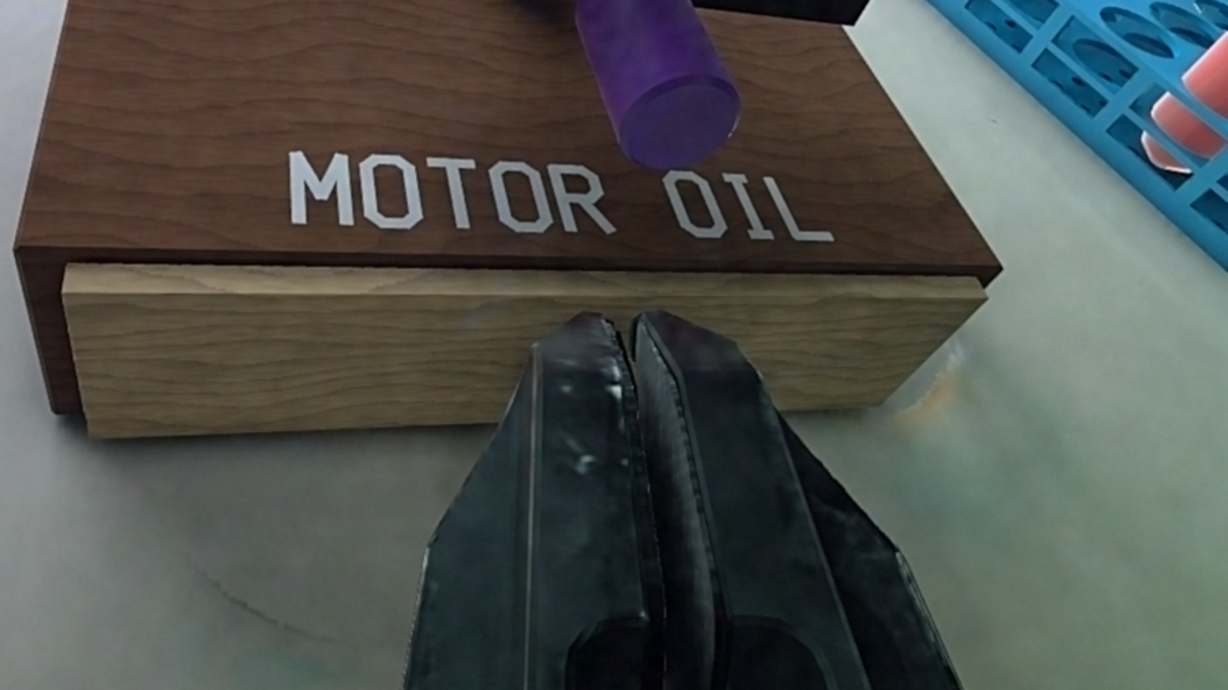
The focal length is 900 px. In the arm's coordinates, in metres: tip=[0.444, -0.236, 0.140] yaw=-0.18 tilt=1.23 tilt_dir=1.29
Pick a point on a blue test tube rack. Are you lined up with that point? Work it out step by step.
Blue test tube rack: pixel (1081, 67)
Where the gripper would land if lowered straight down: (472, 591)
Gap right in the picture ≈ 0.205 m
Gap up in the picture ≈ 0.200 m
Picture right, in the arm's axes = (cos(yaw), sin(yaw)) = (cos(-0.18), sin(-0.18)) = (0.984, -0.179)
Picture up, in the arm's axes = (-sin(yaw), cos(yaw)) = (0.179, 0.984)
Move = gap right × picture right + gap up × picture up = 0.205 × (0.984, -0.179) + 0.200 × (0.179, 0.984) = (0.238, 0.160) m
New position = tip + move = (0.444, -0.236) + (0.238, 0.160) = (0.682, -0.076) m
Distance to move = √(0.238² + 0.160²) = 0.287 m
Lined up (within 0.02 m)? 0.287 ≥ 0.02, so no
